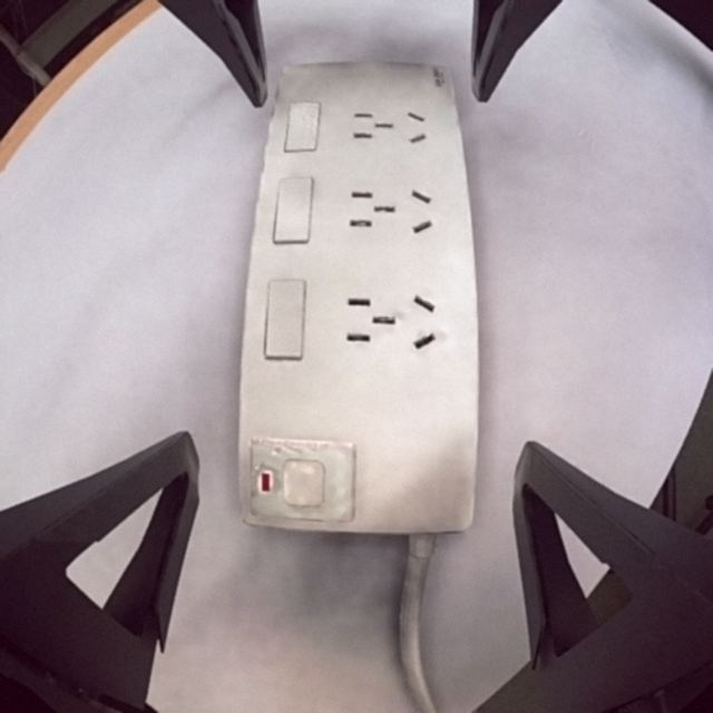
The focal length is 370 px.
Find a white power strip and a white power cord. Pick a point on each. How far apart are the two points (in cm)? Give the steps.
White power strip: at (383, 134), depth ≈ 13.9 cm
White power cord: at (419, 693), depth ≈ 12.3 cm
Offset across the image ≈ 25.6 cm
Depth offset = 13.9 − 12.3 = 1.6 cm
Total distance = √(offset across the image² + depth offset²) = √(25.6² + 1.6²) = 25.6 cm
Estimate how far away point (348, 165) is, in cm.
13.8
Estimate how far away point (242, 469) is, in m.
0.126
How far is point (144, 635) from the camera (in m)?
0.064
